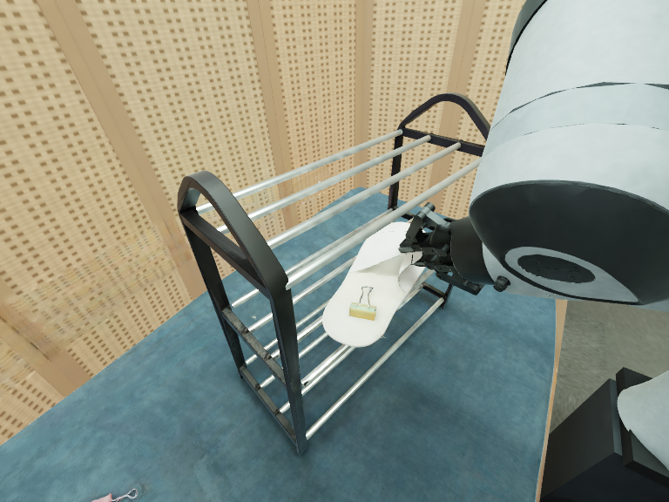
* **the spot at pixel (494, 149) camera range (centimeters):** 15.4
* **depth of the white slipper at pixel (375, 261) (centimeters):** 44.7
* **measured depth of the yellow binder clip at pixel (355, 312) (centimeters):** 37.9
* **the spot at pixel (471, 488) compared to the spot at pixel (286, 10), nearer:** spot at pixel (471, 488)
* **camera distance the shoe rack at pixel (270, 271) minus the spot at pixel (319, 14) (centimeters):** -68.9
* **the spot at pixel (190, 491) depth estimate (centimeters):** 43.5
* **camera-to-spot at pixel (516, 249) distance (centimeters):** 15.0
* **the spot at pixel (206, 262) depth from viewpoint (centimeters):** 38.4
